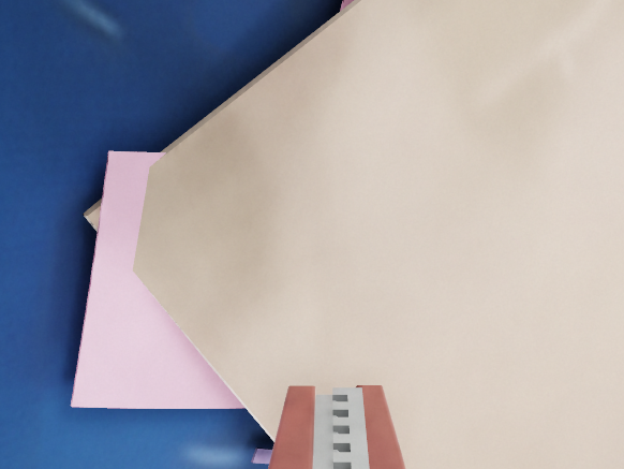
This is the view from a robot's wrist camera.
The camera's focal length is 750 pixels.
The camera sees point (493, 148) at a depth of 14.3 centimetres.
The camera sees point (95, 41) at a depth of 10.2 centimetres.
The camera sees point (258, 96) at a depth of 11.4 centimetres.
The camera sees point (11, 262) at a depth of 10.0 centimetres.
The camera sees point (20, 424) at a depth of 10.5 centimetres.
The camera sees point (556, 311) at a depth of 16.1 centimetres.
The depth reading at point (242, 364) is 12.1 centimetres.
